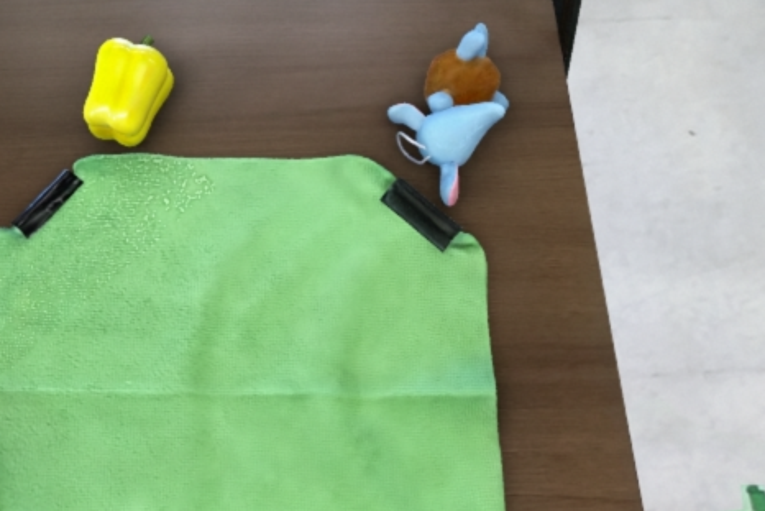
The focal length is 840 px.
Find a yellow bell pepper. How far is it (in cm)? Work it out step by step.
Position in the image: (128, 86)
Opposite edges: (116, 141), (143, 38)
Size in the image = sqrt((143 - 116)^2 + (141 - 38)^2) = 106 px
Actual size ≈ 6.9 cm
Distance = focal length * actual size / size in the image = 840 * 6.9 / 106 = 54.7 cm
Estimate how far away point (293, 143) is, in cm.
53.0
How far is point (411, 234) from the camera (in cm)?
50.3
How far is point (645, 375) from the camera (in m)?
1.196
